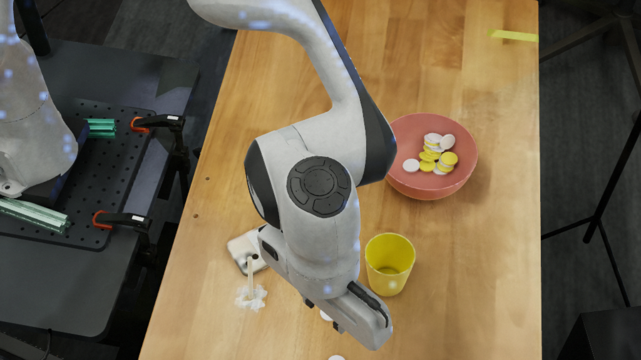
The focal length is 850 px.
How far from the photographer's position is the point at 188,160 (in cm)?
157.5

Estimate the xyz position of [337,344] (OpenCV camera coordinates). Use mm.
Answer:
(26, 249, 1276)

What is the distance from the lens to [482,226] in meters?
1.408

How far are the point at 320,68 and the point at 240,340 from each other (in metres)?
0.487

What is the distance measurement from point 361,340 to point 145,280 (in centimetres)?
107.9

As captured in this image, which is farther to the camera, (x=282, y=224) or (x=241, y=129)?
(x=241, y=129)

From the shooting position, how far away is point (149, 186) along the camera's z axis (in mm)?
1450

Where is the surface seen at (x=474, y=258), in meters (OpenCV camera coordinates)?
(0.250, 0.127, 1.370)

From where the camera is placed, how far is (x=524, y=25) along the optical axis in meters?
1.708

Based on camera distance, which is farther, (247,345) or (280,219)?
(247,345)

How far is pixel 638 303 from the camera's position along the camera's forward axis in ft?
7.132

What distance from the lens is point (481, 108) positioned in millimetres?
1570

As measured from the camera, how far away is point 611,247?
227.8 centimetres

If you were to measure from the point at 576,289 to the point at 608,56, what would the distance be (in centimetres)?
90.3

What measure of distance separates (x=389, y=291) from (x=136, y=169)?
493mm

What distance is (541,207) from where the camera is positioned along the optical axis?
7.741ft

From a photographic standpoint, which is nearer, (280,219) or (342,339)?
(280,219)

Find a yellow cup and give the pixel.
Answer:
(384,253)
